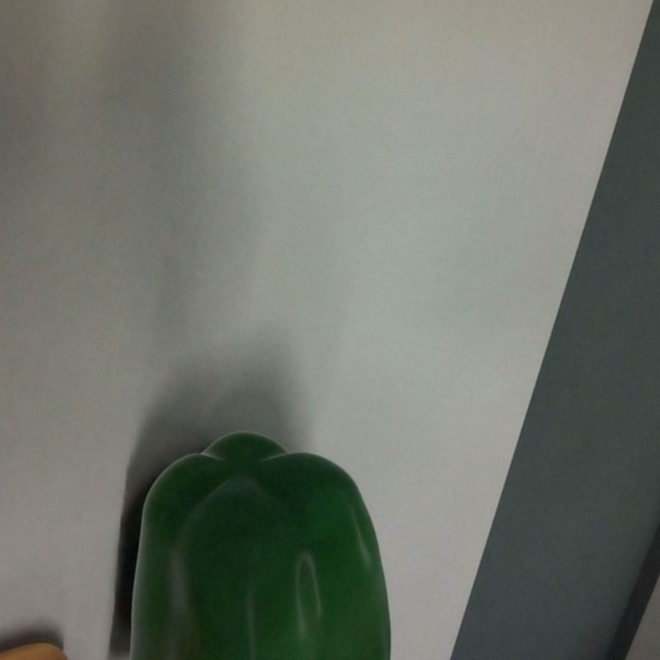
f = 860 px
Work out how far the spot at 292,490 is from the camera's viewpoint. [m] Format: JSON
=> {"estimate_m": 0.206}
camera to the spot at 409,3 distance pls
[m] Format: JSON
=> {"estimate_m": 0.232}
Please tell me the depth of the spot at 485,338 as seen from the camera. [m] Format: JSON
=> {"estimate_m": 0.340}
For the spot at 89,138 and the spot at 247,101, which is farther from the camera? Format: JSON
=> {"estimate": "spot at 247,101"}
What distance separates the spot at 22,386 from the camera (m)? Format: JSON
=> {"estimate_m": 0.189}
